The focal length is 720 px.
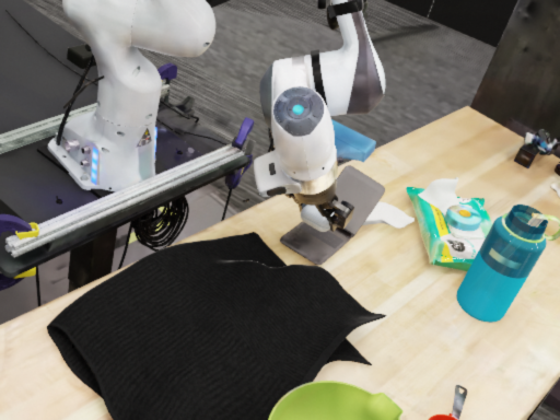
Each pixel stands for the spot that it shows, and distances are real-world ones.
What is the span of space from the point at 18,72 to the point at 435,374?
115.9 centimetres

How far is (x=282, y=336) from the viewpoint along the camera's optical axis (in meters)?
1.08

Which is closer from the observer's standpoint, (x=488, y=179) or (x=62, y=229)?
(x=62, y=229)

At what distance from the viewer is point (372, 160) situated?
5.280 feet

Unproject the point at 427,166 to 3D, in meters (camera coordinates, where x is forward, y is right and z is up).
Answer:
(1.646, 0.338, 0.099)

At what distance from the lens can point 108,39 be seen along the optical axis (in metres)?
1.20

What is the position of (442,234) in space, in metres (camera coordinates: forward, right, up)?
(1.366, 0.310, -0.047)

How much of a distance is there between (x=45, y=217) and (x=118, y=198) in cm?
13.2

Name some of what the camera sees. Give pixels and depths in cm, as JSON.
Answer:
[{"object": "blue water bottle", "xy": [521, 253], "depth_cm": 115.8}, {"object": "white wipe", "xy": [389, 212], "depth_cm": 139.3}, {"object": "black cloth", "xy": [225, 299], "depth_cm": 111.6}]

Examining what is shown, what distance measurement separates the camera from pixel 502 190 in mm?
1641

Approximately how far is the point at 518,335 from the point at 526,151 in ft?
2.08

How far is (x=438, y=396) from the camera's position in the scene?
1.09m

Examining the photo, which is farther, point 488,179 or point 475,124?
point 475,124

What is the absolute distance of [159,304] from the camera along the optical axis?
1084mm

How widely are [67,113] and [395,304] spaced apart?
0.69 meters

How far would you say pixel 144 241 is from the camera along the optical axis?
1565mm

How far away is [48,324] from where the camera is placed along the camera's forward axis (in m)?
1.01

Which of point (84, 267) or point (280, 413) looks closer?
point (280, 413)
